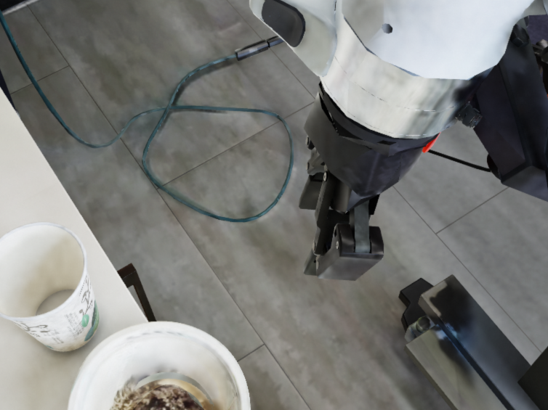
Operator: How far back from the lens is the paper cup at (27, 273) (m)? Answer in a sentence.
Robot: The distance between the lens and the paper cup at (27, 273) is 0.69 m.
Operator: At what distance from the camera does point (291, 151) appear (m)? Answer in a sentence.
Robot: Point (291, 151) lies at roughly 1.85 m from the camera.
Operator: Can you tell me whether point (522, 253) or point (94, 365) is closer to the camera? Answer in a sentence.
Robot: Of point (522, 253) and point (94, 365), the one in front from the camera's view is point (94, 365).
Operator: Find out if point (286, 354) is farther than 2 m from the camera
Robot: no
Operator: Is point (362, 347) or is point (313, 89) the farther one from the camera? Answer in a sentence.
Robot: As for point (362, 347) and point (313, 89), the farther away is point (313, 89).
